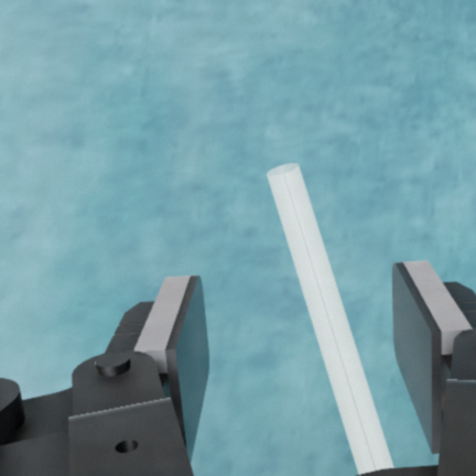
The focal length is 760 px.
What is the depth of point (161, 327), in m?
0.127
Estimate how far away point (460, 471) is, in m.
0.075
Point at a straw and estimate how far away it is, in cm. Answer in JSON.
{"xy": [326, 324], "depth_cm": 23.5}
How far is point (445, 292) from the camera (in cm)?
13.5
